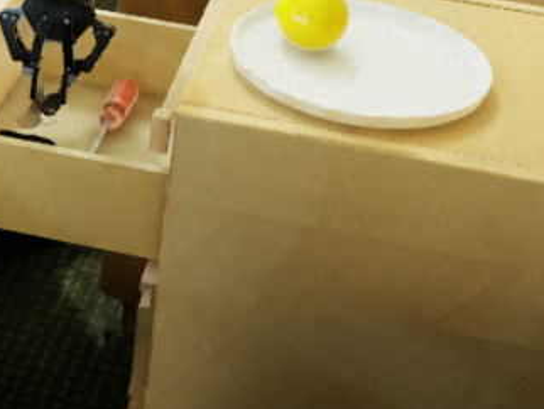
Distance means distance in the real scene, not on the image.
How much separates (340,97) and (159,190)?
0.20 meters

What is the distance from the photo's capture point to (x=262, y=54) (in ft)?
3.72

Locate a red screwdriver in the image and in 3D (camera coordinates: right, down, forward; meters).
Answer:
[125,90], at (-0.182, -0.143, 1.368)

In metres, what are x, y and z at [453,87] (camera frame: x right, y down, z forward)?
(0.181, -0.118, 1.131)

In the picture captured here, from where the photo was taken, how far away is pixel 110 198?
111.8cm

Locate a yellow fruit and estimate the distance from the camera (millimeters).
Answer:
(318, 24), 1120 millimeters

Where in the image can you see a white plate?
(389, 92)

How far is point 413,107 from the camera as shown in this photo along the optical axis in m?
1.08

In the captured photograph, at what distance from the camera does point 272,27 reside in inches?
46.82

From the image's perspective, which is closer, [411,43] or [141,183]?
[141,183]

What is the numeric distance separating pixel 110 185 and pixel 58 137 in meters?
0.23

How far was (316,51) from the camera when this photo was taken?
116.1 centimetres

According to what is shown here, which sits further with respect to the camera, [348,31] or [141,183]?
[348,31]

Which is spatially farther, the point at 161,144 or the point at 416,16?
the point at 416,16

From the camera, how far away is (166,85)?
1416 millimetres

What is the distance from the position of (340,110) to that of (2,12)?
0.44 meters

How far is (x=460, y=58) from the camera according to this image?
1185 mm

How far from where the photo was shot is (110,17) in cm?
137.4

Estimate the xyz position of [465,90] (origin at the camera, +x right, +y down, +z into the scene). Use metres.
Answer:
(0.192, -0.114, 1.126)

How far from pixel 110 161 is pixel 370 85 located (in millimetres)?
271
